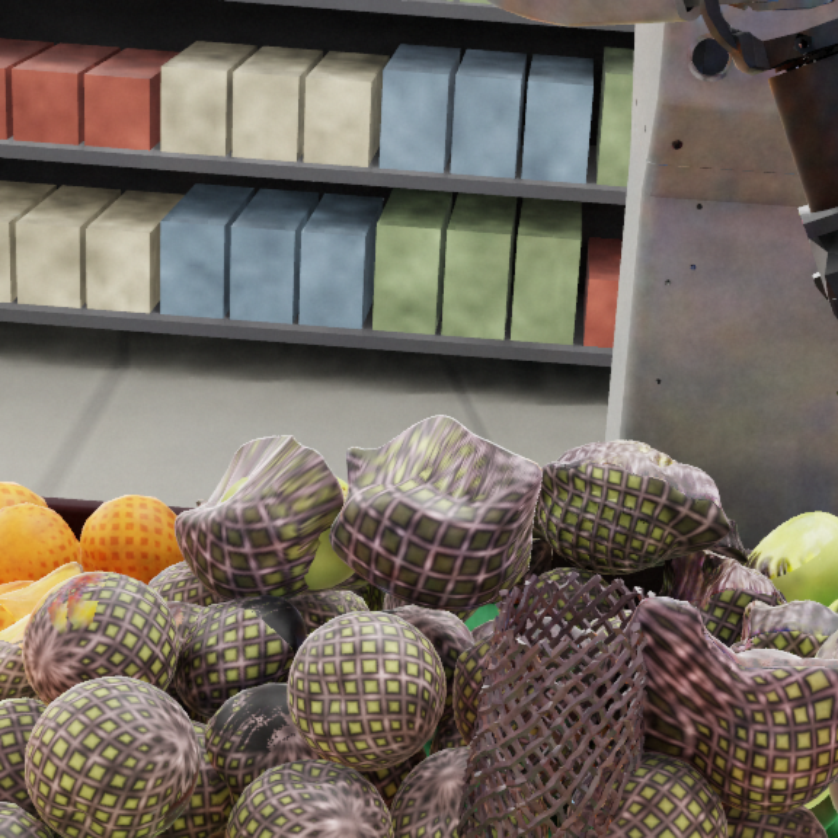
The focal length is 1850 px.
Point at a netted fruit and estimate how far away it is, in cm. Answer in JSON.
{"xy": [469, 495], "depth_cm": 87.2}
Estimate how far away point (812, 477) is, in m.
1.405
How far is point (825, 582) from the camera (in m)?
1.149
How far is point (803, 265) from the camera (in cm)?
134.9
